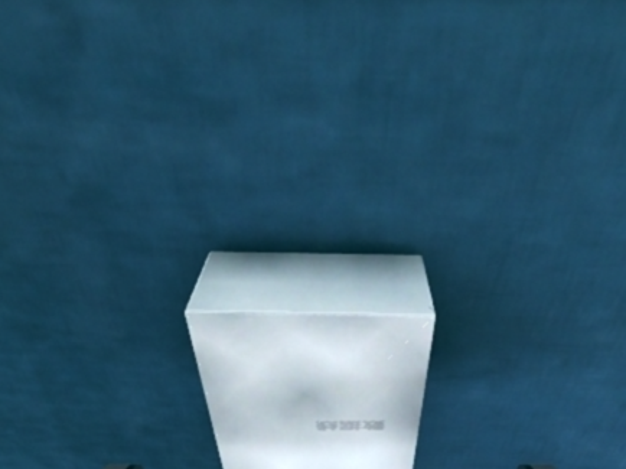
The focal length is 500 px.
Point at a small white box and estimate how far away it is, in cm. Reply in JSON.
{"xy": [345, 390], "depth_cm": 12.2}
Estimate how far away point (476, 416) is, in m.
0.167
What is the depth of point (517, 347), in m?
0.147
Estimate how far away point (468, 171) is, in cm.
11.4
